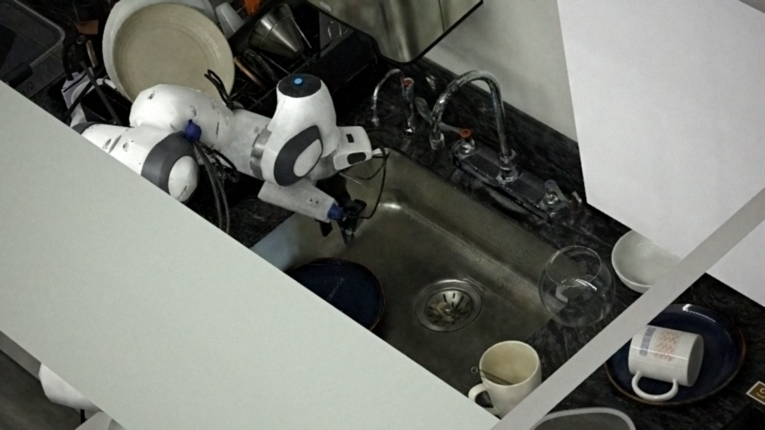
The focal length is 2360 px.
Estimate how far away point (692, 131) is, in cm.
301.7
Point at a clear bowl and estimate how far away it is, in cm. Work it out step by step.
Position in the image: (571, 288)
Endpoints: (576, 245), (576, 327)
Size in the image = 327 - 245 = 82 px
Real size ≈ 13.3 cm
Distance from the camera = focal length · real size / size in the image = 2360 · 13.3 / 82 = 382.8 cm
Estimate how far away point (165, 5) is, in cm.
410.5
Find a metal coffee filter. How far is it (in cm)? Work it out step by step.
Position in the image: (284, 39)
Endpoints: (276, 53), (289, 7)
Size in the image = √((289 - 276)² + (53 - 7)²) = 48 px
Real size ≈ 8.5 cm
Distance from the camera = focal length · real size / size in the image = 2360 · 8.5 / 48 = 417.9 cm
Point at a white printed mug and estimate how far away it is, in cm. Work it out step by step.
Position in the image: (660, 353)
Endpoints: (657, 401), (670, 329)
Size in the image = √((670 - 657)² + (401 - 329)²) = 73 px
Real size ≈ 11.4 cm
Distance from the camera = focal length · real size / size in the image = 2360 · 11.4 / 73 = 368.5 cm
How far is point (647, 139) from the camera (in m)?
3.112
